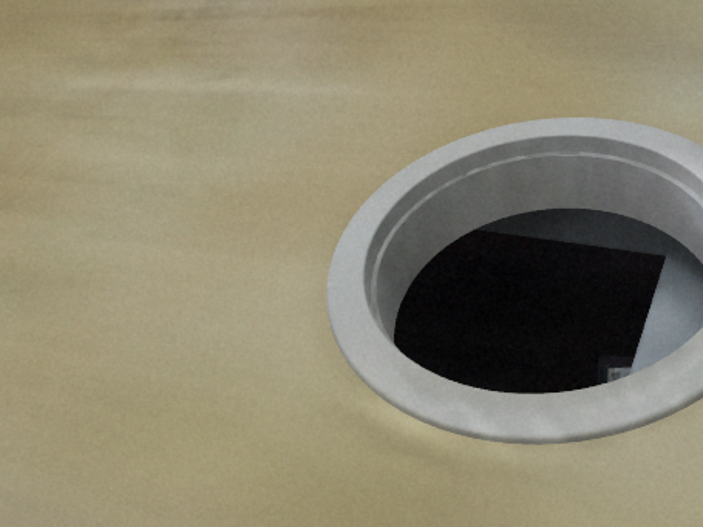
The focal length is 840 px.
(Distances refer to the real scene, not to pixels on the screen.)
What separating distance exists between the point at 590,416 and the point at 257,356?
7.0 cm

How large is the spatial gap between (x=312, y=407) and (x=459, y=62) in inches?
4.80

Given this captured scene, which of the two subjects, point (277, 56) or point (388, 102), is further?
point (277, 56)

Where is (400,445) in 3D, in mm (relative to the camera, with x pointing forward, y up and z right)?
(152, -32, 9)

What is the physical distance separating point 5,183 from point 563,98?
168mm

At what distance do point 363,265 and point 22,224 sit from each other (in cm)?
11.0

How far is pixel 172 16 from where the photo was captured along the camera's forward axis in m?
0.320

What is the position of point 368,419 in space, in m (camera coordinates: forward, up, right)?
(0.158, -0.029, 0.003)

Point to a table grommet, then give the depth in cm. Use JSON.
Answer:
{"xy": [521, 164], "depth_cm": 20.7}

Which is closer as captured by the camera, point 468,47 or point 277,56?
point 468,47

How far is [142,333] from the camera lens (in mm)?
192

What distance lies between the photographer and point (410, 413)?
0.156 metres

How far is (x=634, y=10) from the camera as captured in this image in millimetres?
237

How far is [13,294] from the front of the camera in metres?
0.216

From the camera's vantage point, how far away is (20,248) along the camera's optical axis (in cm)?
23.0

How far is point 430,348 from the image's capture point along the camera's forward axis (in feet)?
4.154

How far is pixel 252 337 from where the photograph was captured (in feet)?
0.597
